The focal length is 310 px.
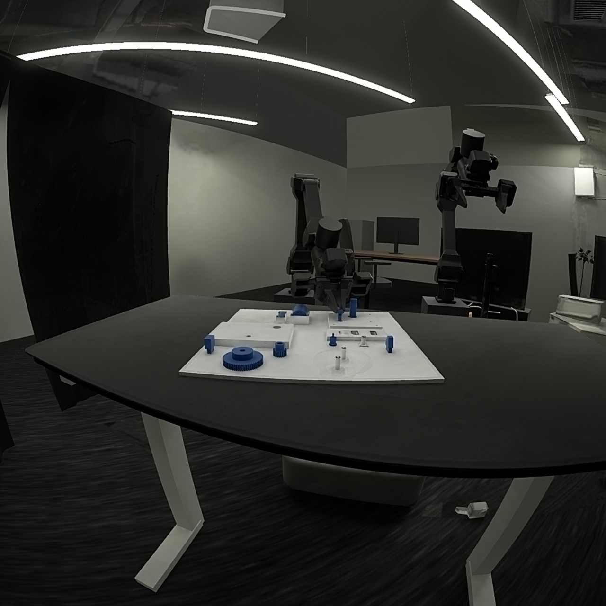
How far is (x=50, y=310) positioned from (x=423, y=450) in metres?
1.808

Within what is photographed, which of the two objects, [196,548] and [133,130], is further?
[133,130]

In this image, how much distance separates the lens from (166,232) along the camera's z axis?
2.159m

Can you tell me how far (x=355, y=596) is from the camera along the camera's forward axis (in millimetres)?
590

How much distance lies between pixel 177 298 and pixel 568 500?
5.654ft

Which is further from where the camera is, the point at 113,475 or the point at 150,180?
the point at 150,180

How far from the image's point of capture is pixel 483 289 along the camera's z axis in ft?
5.055

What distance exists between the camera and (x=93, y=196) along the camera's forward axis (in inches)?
59.08

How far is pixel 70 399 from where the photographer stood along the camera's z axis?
141.2 centimetres

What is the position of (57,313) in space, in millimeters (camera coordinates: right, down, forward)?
(-1368, 57, 1344)

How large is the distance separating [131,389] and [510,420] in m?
0.487

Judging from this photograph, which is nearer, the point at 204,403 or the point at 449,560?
the point at 204,403

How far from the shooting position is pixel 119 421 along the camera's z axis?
138.4 centimetres

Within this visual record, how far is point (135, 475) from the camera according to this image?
1029 millimetres

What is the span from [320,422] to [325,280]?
0.399 m

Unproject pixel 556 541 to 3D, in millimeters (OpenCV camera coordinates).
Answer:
(898, 846, 587)

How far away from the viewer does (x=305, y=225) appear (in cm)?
97.5
